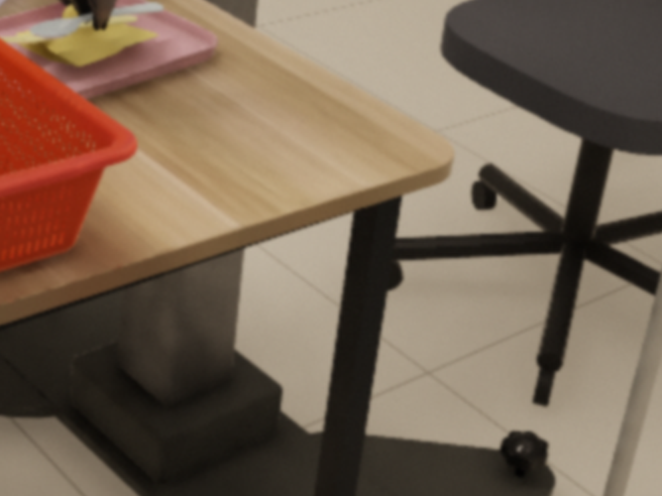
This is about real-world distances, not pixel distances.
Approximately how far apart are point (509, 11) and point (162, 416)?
0.89 m

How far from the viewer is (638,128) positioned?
2.07 meters

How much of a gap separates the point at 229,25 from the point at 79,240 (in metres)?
0.46

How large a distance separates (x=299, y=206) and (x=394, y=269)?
1263 millimetres

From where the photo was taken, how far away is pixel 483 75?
7.274 feet

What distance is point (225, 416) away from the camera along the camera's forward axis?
1.96m

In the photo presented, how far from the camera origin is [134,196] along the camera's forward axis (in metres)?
1.20

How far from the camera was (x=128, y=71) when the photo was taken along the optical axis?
1396mm

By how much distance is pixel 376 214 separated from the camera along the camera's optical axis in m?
1.34

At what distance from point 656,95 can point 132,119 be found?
1.04 m

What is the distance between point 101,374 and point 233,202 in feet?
2.75

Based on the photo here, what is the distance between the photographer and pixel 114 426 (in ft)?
6.49

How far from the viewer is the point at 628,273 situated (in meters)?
2.43

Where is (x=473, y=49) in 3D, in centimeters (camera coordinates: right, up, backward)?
(21.5, 30.0, -222.0)

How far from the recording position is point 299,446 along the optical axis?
2.04 meters

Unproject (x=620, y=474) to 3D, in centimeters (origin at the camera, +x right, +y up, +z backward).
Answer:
(31.3, -24.5, -161.8)

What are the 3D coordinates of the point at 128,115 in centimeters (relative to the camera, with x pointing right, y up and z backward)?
(-18.4, 12.0, -132.6)
